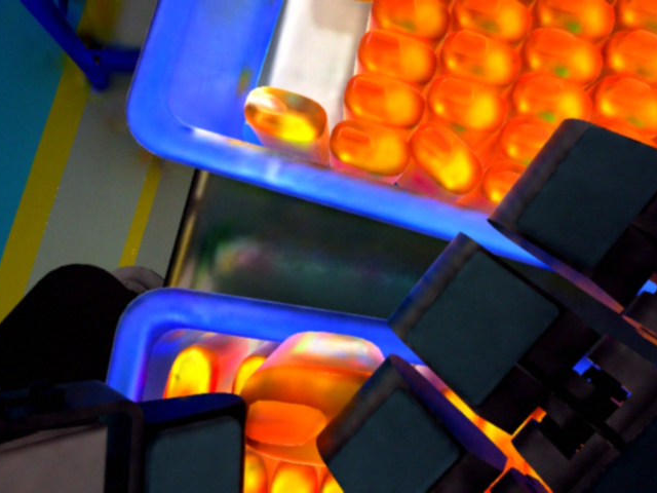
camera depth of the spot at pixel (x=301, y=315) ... 0.208 metres
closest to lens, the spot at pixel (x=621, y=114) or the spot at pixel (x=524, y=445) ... the spot at pixel (x=524, y=445)
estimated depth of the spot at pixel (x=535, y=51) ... 0.215 metres
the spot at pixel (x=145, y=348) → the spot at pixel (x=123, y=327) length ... 0.014 metres
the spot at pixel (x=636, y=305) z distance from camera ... 0.074 metres
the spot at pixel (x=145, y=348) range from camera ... 0.210 metres
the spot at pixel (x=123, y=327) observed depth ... 0.210 metres
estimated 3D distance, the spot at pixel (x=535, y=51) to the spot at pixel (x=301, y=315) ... 0.174 metres
